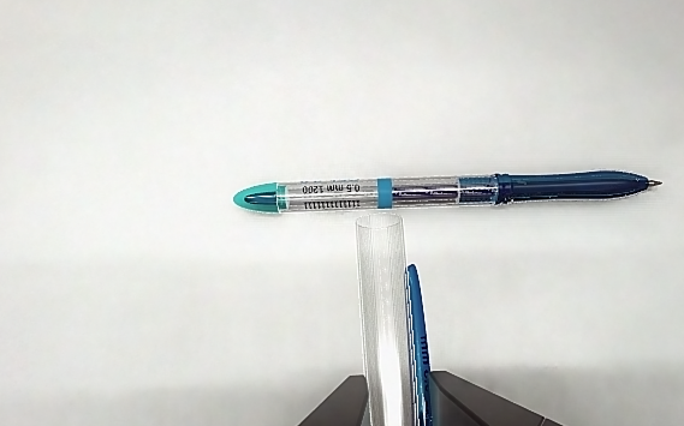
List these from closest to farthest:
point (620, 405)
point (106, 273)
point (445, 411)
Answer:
1. point (445, 411)
2. point (620, 405)
3. point (106, 273)

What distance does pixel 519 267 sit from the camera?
0.481 feet

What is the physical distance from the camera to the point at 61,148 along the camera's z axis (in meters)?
0.17

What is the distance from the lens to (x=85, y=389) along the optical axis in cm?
14.0

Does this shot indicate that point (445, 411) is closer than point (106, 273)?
Yes

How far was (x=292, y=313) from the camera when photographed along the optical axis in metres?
0.14

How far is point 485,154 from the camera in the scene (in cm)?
16.0

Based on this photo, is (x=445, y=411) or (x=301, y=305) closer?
(x=445, y=411)

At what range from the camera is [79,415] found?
0.451 ft

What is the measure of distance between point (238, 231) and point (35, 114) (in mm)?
86

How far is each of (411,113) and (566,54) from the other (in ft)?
0.20

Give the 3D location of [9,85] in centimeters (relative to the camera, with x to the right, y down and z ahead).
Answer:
(-11.9, -4.4, 17.6)

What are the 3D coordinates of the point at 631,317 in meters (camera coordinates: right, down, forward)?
(0.093, 0.034, 0.140)

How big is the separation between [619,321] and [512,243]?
42 mm

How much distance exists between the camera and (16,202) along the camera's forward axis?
6.36 inches

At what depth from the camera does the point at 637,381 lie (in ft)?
0.44

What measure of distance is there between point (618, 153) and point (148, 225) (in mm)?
163
